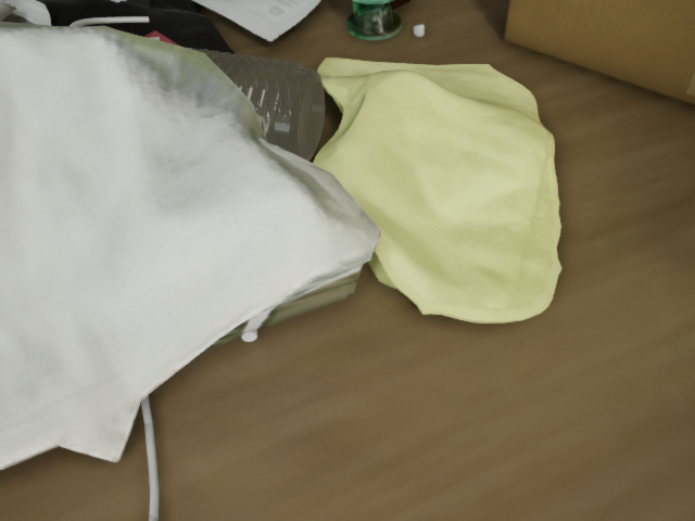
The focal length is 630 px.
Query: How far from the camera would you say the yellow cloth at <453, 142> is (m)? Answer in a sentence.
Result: The distance between the lens and the yellow cloth at <453, 142> is 0.370m.
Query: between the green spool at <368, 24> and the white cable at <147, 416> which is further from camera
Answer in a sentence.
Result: Of the green spool at <368, 24> and the white cable at <147, 416>, the one with the larger depth is the green spool.
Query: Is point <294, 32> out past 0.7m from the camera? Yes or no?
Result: no
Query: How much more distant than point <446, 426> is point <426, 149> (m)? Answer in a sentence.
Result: Measured from the camera, point <426, 149> sits behind point <446, 426> by 0.079m.
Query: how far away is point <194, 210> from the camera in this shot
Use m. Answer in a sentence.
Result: From the viewpoint of this photo, point <194, 210> is 0.283m away.
